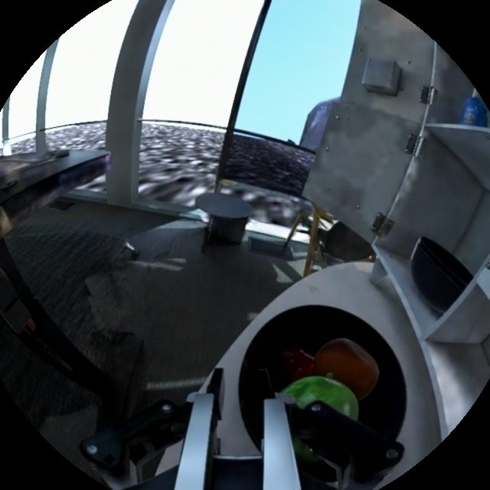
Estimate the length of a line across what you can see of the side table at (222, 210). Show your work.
Real span ≈ 39.4 cm
Edges: (220, 238), (224, 193)
Span in the image = √((224 - 220)² + (238 - 193)²) = 45 px
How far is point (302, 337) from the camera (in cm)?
19.7
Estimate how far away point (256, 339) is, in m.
0.141
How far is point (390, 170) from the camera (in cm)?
30.3
